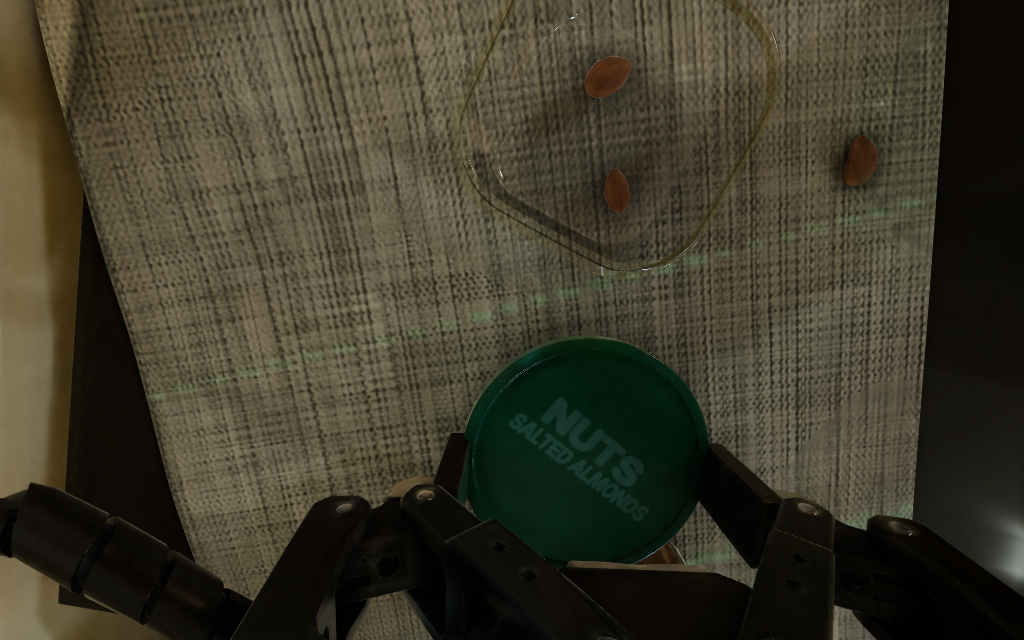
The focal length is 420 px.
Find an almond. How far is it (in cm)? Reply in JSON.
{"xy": [604, 80], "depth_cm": 14.9}
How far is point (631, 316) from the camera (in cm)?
17.4
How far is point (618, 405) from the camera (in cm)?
14.4
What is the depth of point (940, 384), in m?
0.185
